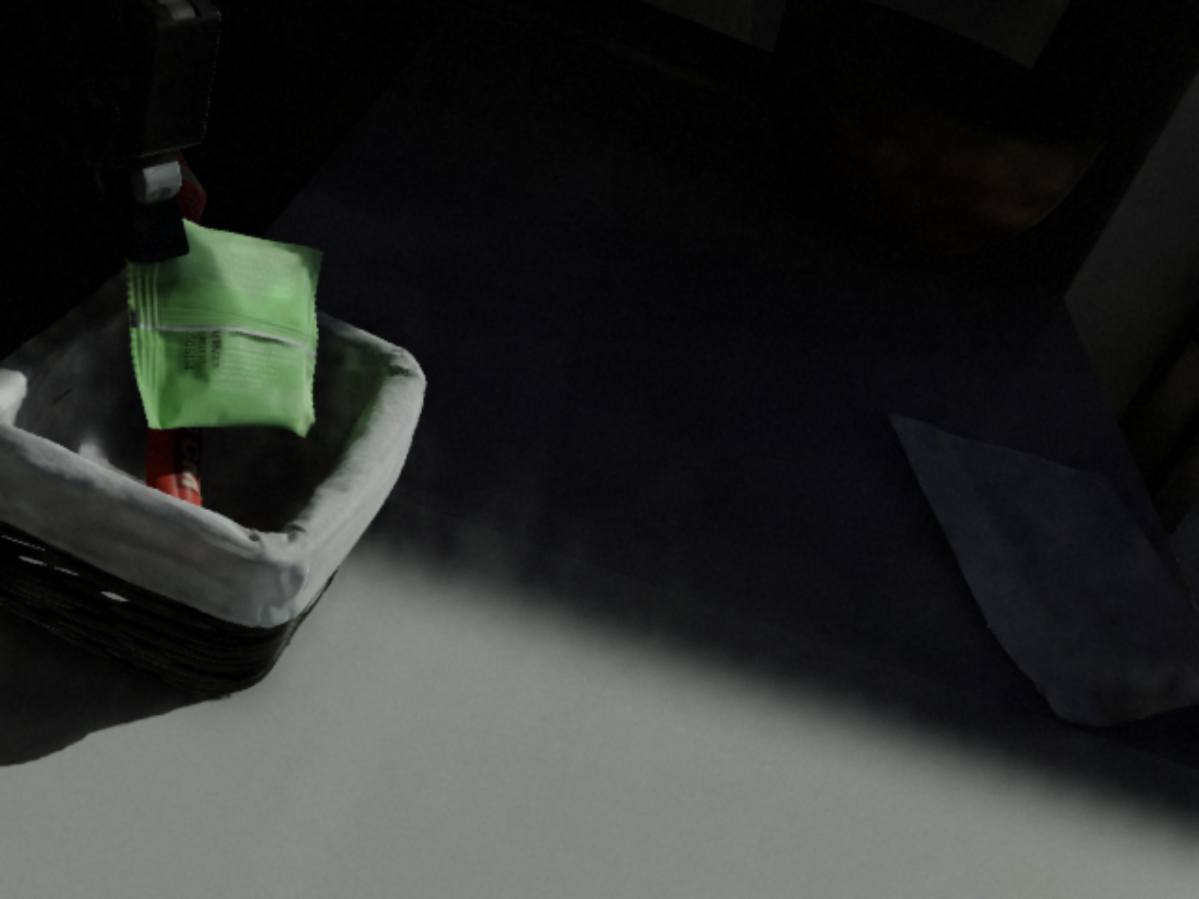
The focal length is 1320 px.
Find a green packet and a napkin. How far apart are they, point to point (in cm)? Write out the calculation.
Green packet: at (227, 328), depth: about 54.0 cm
Napkin: at (1089, 650), depth: about 76.8 cm
Difference in the image plane: about 46.7 cm
Depth difference = 76.8 - 54.0 = 22.8 cm
Distance = sqrt(difference in the image plane^2 + depth difference^2) = sqrt(46.7^2 + 22.8^2) = 52.0 cm
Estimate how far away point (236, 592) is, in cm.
48.7
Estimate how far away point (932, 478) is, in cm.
86.6
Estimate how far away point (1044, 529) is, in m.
0.870
